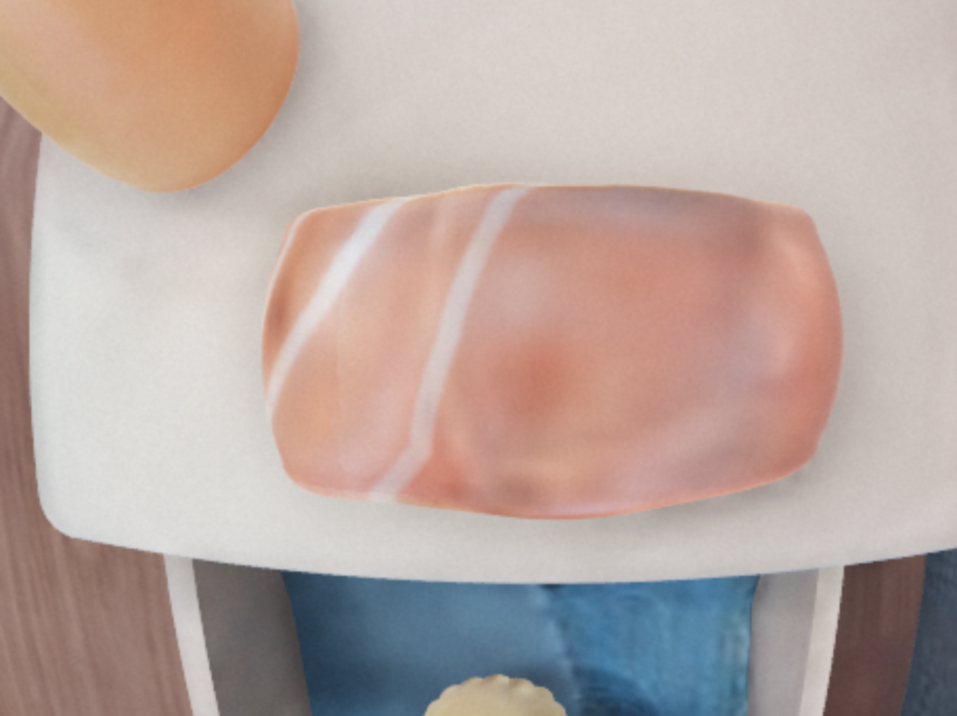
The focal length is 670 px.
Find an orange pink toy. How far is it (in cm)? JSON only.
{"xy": [719, 327], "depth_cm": 5.3}
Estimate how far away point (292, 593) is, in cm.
13.0
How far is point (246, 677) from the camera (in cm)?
10.5
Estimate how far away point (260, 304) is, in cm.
7.9
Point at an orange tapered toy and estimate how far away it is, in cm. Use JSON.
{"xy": [156, 74], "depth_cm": 5.6}
